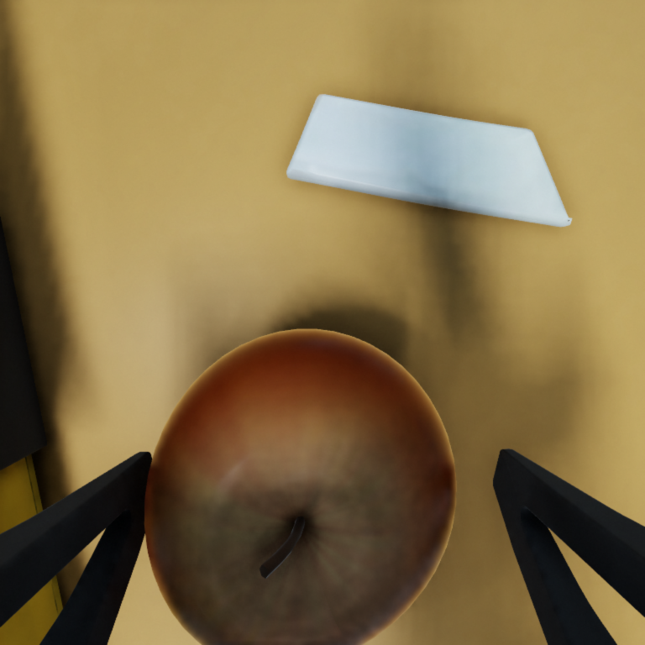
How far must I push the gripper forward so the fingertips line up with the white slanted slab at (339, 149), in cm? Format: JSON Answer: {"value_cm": 6.1}
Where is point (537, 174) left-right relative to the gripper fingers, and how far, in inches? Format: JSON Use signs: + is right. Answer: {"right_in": 2.9}
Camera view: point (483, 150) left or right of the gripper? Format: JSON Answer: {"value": "right"}
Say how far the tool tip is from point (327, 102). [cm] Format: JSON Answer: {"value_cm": 11.9}
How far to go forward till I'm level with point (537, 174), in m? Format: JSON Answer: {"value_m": 0.058}
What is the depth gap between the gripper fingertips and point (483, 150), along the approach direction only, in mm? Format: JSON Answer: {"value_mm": 60}
